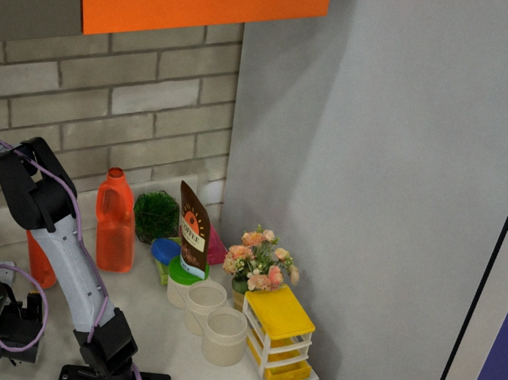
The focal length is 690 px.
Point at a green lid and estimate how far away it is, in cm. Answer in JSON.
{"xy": [188, 278], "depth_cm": 139.1}
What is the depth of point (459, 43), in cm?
93.5
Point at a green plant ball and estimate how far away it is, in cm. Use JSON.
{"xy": [151, 215], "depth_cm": 156.1}
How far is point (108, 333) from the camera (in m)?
1.154
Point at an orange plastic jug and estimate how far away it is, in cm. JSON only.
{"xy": [117, 209], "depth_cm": 144.4}
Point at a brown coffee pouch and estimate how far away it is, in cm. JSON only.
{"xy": [191, 225], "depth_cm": 136.3}
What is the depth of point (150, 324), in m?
1.396
